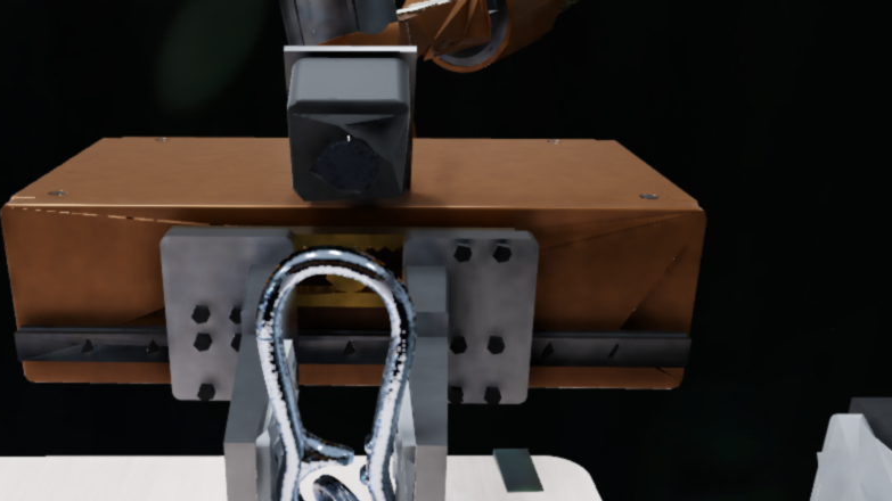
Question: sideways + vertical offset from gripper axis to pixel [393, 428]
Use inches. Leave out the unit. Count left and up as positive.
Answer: (-0.5, -0.9)

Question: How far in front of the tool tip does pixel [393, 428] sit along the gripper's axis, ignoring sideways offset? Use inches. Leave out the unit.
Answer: 2.0

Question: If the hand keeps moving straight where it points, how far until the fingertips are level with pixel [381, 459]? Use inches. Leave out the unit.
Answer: 2.0

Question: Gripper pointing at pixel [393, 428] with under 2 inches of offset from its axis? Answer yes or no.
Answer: yes

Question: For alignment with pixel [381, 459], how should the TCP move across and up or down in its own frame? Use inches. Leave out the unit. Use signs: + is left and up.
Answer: (-0.4, -1.0)

